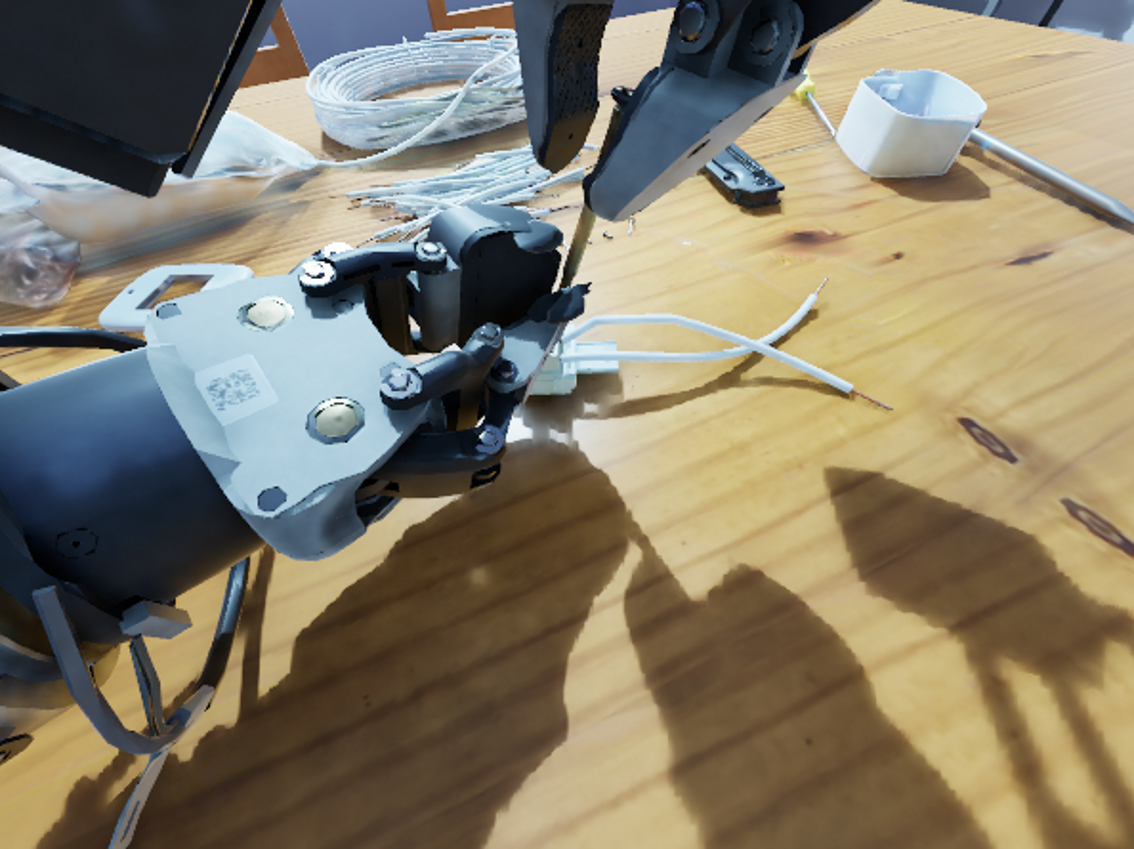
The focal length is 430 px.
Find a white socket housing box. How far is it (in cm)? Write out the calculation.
Position in the image: (877, 124)
Endpoints: (855, 91), (956, 154)
Size in the image = sqrt((956 - 855)^2 + (154 - 91)^2) = 119 px
True size: about 8.9 cm
Depth = focal length * true size / size in the image = 430 * 8.9 / 119 = 32.2 cm
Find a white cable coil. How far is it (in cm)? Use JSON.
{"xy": [485, 113], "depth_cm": 39.5}
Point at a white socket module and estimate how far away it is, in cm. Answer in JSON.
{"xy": [550, 376], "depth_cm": 20.1}
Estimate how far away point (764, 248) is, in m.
0.280
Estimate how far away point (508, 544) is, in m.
0.169
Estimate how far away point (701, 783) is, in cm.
12.3
